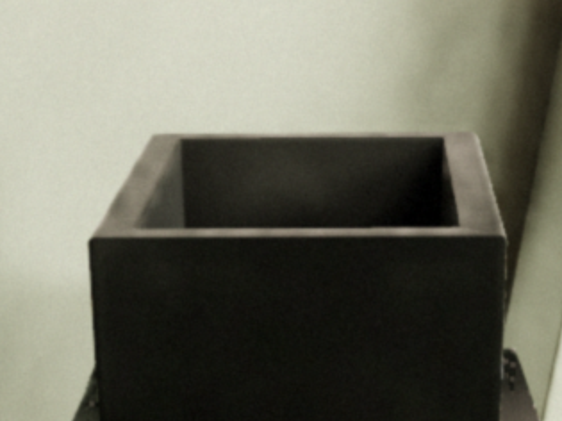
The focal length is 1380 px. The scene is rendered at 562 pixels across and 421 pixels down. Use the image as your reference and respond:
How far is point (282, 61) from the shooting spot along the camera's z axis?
30.5 cm

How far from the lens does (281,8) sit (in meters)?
0.302

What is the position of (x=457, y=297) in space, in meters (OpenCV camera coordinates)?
(0.019, 0.009, 0.147)

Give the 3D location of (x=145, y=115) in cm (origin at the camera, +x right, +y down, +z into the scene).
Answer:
(-3.0, -2.2, 31.0)

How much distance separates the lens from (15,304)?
12.82 inches

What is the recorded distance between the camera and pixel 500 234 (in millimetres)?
145

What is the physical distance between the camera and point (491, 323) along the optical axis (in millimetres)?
148

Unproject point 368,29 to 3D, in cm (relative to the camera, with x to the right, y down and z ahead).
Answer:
(1.9, -4.0, 30.2)

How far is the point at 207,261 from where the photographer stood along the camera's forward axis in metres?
0.148

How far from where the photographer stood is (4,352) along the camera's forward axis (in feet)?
1.081

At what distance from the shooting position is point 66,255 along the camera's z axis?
32.1 cm

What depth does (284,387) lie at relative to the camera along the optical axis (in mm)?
152
